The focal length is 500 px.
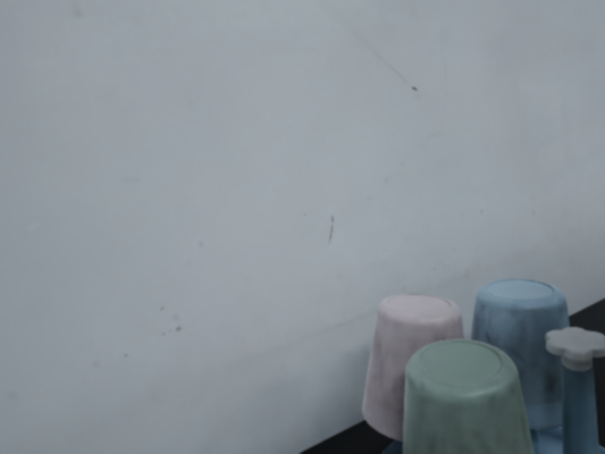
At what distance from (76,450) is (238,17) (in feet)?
1.066

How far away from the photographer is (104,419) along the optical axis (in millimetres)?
346

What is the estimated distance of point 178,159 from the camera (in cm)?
35.3

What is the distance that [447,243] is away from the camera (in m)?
0.488

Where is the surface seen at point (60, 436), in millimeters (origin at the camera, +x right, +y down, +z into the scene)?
(-162, 140, 333)

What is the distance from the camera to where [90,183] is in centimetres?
32.7

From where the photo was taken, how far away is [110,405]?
0.347 metres

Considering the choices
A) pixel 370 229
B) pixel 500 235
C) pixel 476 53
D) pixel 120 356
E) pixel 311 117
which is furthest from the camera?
pixel 500 235

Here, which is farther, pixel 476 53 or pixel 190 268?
pixel 476 53

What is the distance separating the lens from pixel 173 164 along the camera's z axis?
35.2cm

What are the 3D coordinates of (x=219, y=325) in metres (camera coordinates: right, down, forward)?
(-0.063, 0.075, 0.380)

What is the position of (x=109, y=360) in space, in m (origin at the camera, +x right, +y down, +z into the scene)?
(-0.133, 0.092, 0.343)

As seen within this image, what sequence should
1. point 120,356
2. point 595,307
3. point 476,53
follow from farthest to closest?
point 595,307
point 476,53
point 120,356

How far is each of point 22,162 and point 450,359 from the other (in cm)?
27.8

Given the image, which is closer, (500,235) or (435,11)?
(435,11)

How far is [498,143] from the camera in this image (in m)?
0.509

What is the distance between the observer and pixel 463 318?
20.03 inches

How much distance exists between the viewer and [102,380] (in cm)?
34.3

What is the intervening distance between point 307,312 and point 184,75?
21.0cm

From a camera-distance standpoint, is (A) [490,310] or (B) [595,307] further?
(B) [595,307]

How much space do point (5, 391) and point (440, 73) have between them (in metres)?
0.428

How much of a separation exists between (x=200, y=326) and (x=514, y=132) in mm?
374

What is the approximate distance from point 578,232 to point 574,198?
0.042 meters
